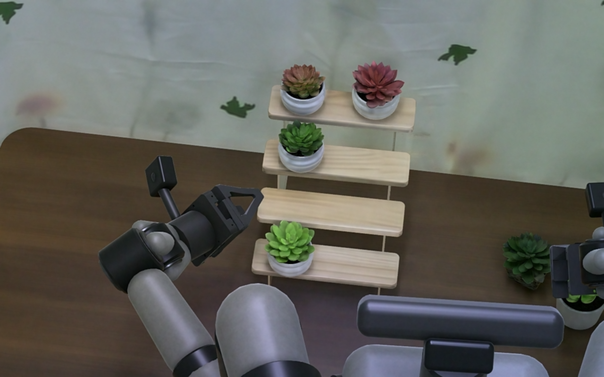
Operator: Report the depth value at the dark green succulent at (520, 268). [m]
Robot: 2.27 m
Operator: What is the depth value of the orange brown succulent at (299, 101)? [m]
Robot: 2.22 m
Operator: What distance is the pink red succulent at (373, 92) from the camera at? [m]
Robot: 2.23 m
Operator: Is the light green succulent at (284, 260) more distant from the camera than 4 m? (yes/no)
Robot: no
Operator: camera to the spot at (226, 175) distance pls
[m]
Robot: 2.43 m
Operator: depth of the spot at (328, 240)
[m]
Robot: 2.36 m
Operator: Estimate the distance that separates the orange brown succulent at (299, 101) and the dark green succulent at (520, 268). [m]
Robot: 0.38 m
